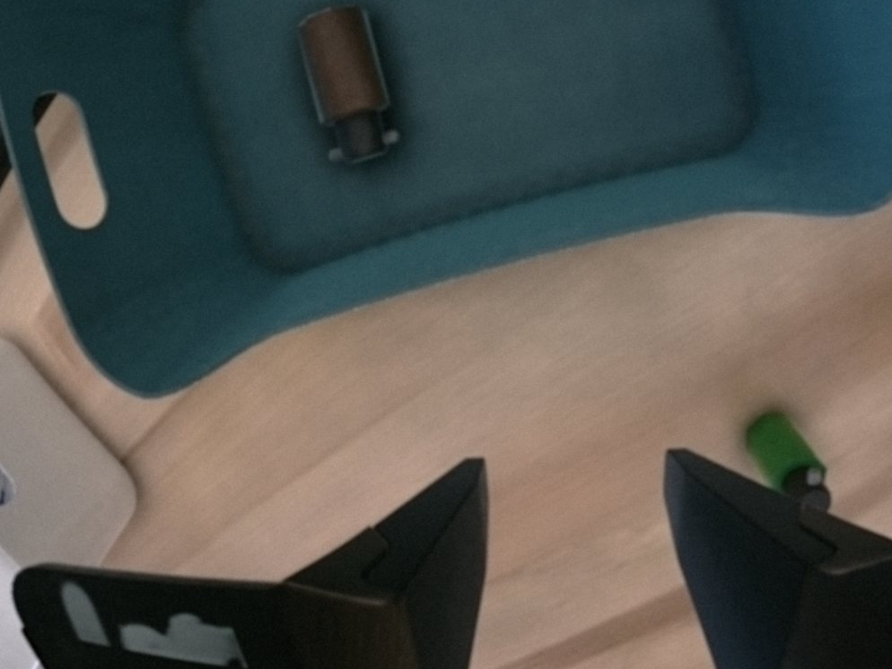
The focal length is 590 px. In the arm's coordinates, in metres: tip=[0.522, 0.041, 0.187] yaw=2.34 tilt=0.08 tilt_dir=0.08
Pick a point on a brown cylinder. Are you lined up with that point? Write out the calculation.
Brown cylinder: at (343, 48)
Spot straight below the gripper: (568, 325)
Gap right in the picture ≈ -0.060 m
Gap up in the picture ≈ 0.093 m
Picture right, in the arm's axes = (cos(yaw), sin(yaw)) = (cos(2.34), sin(2.34)) = (-0.696, 0.718)
Picture up, in the arm's axes = (-sin(yaw), cos(yaw)) = (-0.718, -0.696)
Move = gap right * picture right + gap up * picture up = -0.060 * (-0.696, 0.718) + 0.093 * (-0.718, -0.696) = (-0.025, -0.108) m
Goal = tip + move = (0.522, 0.041) + (-0.025, -0.108) = (0.497, -0.067) m
Length of the move = sqrt((-0.025)^2 + (-0.108)^2) = 0.111 m
Lined up (within 0.02 m)? 0.111 >= 0.02, so no
